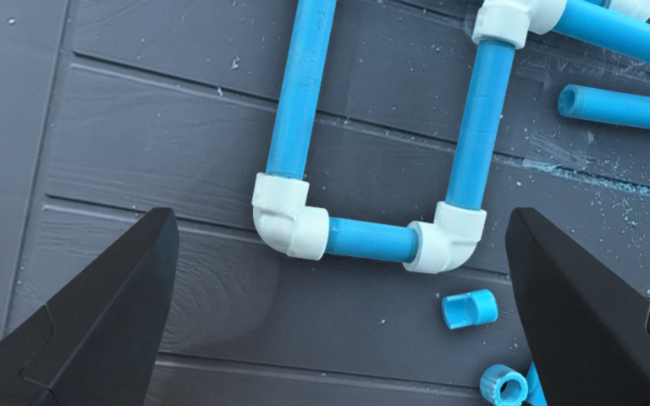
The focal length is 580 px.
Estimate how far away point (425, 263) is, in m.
0.339
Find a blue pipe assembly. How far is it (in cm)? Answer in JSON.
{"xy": [300, 238], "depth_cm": 31.6}
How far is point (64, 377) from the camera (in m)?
0.081
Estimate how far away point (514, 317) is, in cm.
39.2
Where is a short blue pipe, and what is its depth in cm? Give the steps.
Location: (513, 392)
Edges: (480, 385), (527, 385)
Apparent size = 527 − 480 = 47 px
True size ≈ 3.0 cm
Depth = focal length × true size / apparent size = 580 × 3.0 / 47 = 37.0 cm
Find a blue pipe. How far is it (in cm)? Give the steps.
Location: (631, 112)
Edges: (602, 122), (607, 90)
Apparent size = √((607 − 602)² + (122 − 90)²) = 32 px
True size ≈ 2.1 cm
Depth = focal length × true size / apparent size = 580 × 2.1 / 32 = 38.1 cm
